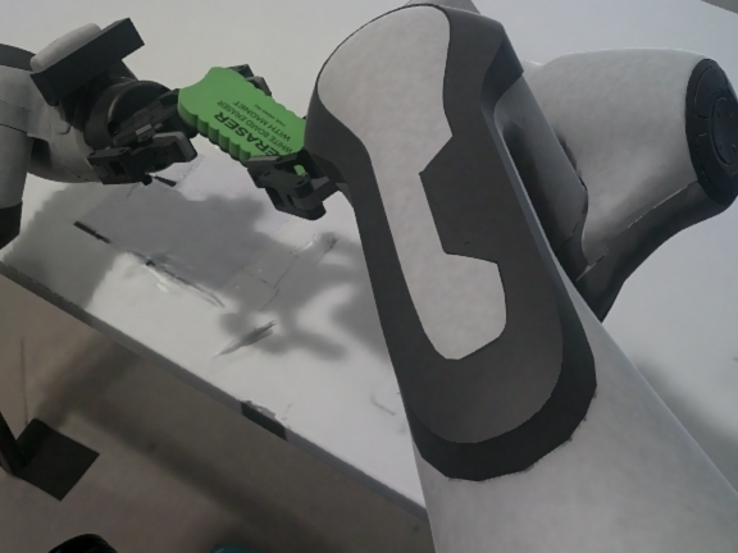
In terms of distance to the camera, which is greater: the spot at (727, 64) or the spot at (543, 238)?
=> spot at (727, 64)
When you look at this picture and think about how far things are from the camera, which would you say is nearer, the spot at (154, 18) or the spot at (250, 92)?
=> spot at (250, 92)
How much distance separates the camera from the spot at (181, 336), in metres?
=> 1.000
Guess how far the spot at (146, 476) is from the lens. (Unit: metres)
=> 1.732
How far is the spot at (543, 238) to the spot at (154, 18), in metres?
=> 1.038
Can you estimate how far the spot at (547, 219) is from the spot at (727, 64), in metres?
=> 0.901
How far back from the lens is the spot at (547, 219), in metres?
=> 0.465
